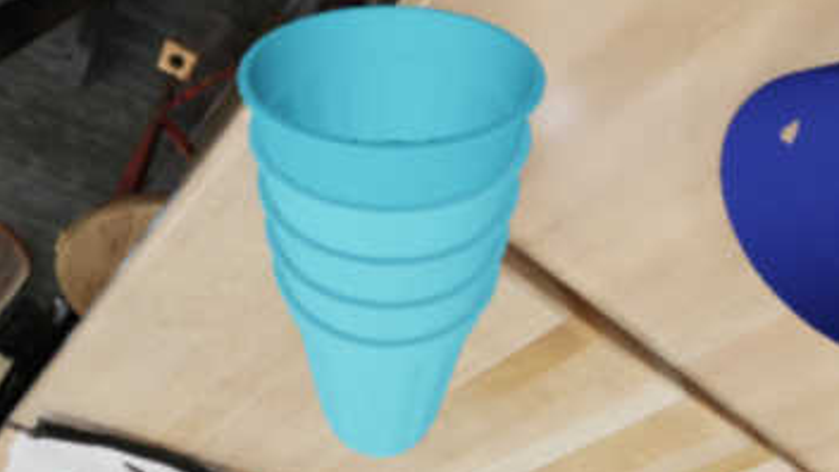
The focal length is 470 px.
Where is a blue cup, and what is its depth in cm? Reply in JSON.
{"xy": [413, 103], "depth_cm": 16.2}
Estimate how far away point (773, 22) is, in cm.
15.5
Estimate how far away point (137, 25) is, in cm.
117.1
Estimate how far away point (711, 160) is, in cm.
18.3
